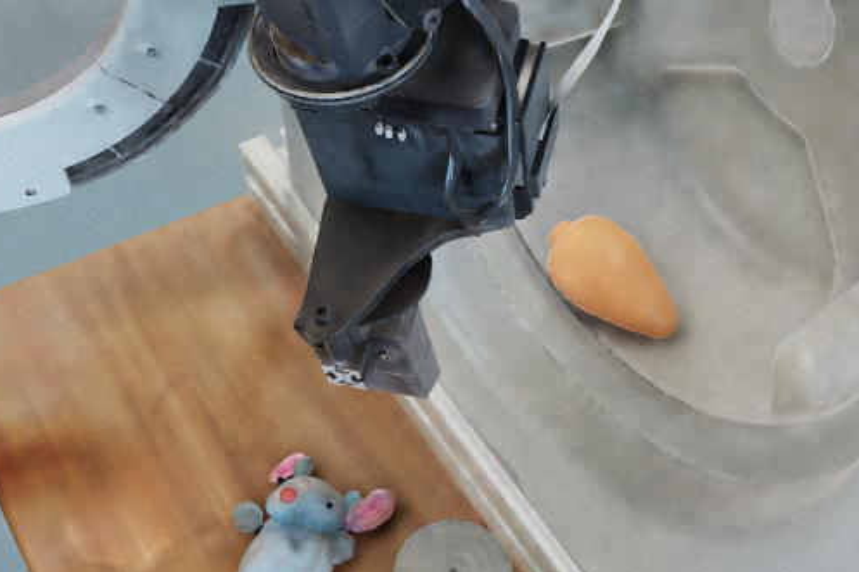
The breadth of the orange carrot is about 3 cm.
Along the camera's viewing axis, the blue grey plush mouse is 39 cm out.
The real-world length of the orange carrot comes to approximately 6 cm.
